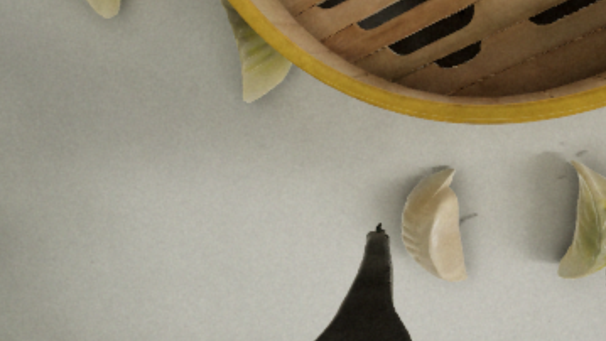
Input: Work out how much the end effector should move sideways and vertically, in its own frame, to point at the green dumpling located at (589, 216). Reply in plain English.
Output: The sideways and vertical offset from the gripper's axis to the green dumpling located at (589, 216) is 5.9cm right and 1.7cm down.
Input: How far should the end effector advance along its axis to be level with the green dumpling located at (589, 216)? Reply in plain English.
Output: The fingertips would draw even with the green dumpling located at (589, 216) after a forward move of 4.8cm.
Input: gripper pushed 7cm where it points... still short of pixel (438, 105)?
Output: no
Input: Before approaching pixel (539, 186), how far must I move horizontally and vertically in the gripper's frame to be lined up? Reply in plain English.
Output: To center pixel (539, 186) on the tool axis, the gripper moves 4.9cm right and 1.5cm down.
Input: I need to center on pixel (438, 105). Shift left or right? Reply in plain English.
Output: In this image, pixel (438, 105) sits on the gripper's left.
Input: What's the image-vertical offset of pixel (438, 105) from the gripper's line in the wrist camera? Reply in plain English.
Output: In the eye-in-hand camera, the up/down gap between the gripper's aim and pixel (438, 105) is 3.6cm up.
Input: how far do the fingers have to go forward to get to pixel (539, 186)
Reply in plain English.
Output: Depth-wise, along the approach, pixel (539, 186) lies in front of the fingers by 7.4cm.
